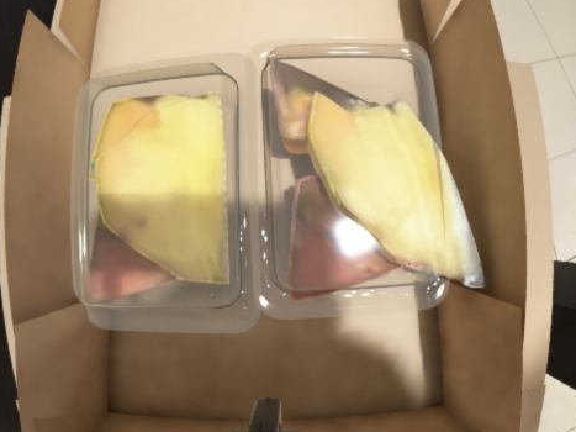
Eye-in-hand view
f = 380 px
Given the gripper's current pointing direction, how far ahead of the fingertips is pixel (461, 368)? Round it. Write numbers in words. two centimetres
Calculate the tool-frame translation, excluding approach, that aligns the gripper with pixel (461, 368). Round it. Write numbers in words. right ten centimetres / up one centimetre
